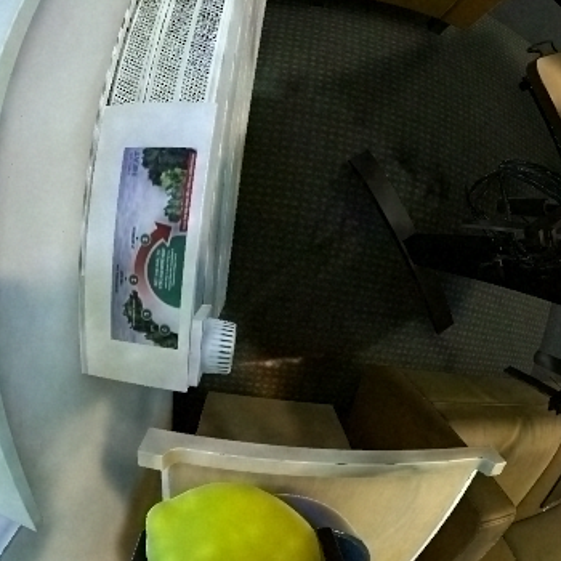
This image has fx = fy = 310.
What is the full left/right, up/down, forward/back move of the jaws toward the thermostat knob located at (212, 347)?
31mm left / 45mm up / 221mm forward

